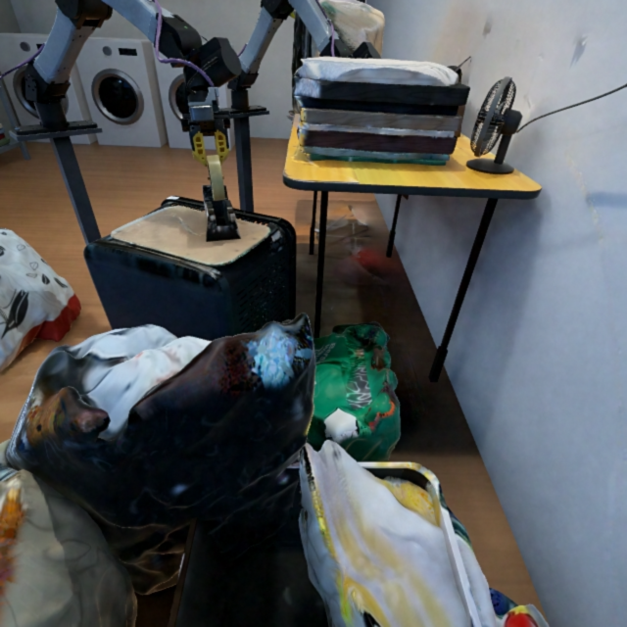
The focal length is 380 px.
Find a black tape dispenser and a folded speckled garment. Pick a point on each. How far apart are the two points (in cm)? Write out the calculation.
Black tape dispenser: pixel (221, 229), depth: about 84.0 cm
Folded speckled garment: pixel (458, 119), depth: about 85.3 cm
Offset in the image plane: about 59.0 cm
Depth offset = 85.3 - 84.0 = 1.3 cm
Distance = sqrt(offset in the image plane^2 + depth offset^2) = sqrt(59.0^2 + 1.3^2) = 59.0 cm
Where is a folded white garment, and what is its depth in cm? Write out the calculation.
Position in the image: (408, 72)
Opposite edges: (300, 67), (457, 74)
Size in pixels = sqrt((457 - 300)^2 + (74 - 67)^2) = 157 px
Physical size: about 34.9 cm
Depth = focal length * physical size / size in pixels = 380 * 34.9 / 157 = 84.5 cm
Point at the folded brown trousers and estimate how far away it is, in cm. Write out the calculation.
Position in the image: (376, 143)
Opposite edges: (297, 137), (455, 146)
Size in pixels = sqrt((455 - 297)^2 + (146 - 137)^2) = 158 px
Physical size: about 37.5 cm
Depth = focal length * physical size / size in pixels = 380 * 37.5 / 158 = 90.2 cm
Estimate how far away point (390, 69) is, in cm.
78.4
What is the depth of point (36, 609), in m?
0.41
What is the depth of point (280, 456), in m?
0.62
